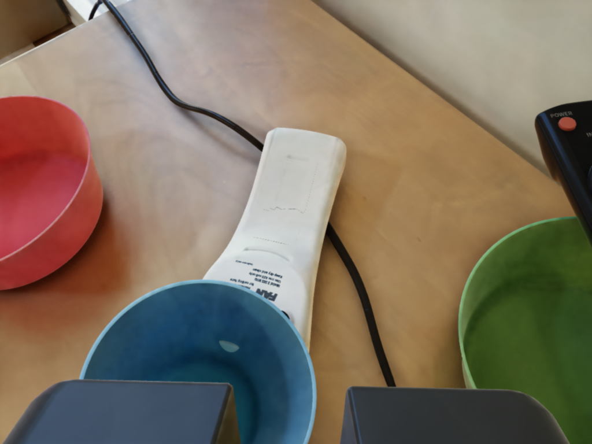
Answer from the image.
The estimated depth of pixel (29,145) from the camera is 32.3 centimetres.
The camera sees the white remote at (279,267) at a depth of 24.1 centimetres.
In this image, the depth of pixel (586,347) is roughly 24.1 centimetres.
